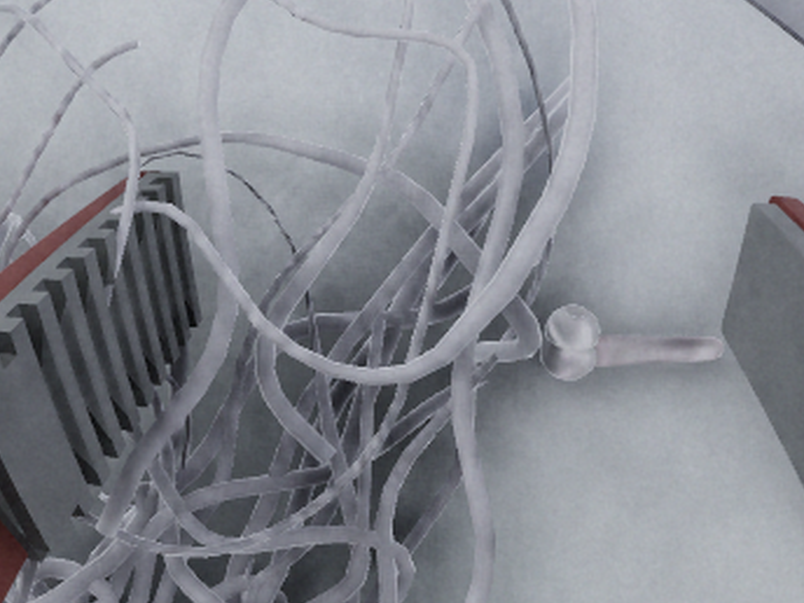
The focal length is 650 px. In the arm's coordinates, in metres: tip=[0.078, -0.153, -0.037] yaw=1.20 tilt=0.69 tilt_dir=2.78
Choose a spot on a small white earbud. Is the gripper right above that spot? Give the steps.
Small white earbud: at (562, 342)
Where the gripper would land: (462, 293)
Gap right in the picture ≈ 0.014 m
Gap up in the picture ≈ -0.008 m
Picture right, in the arm's axes = (cos(yaw), sin(yaw)) = (cos(1.20), sin(1.20)) = (0.362, 0.932)
Picture up, in the arm's axes = (-sin(yaw), cos(yaw)) = (-0.932, 0.362)
Move = gap right · picture right + gap up · picture up = 0.014 · (0.362, 0.932) + (-0.008) · (-0.932, 0.362) = (0.013, 0.010) m
Goal = tip + move = (0.078, -0.153) + (0.013, 0.010) = (0.091, -0.143) m
Distance to move = √(0.013² + 0.010²) = 0.016 m
Lined up (within 0.02 m)? 0.016 < 0.02, so yes
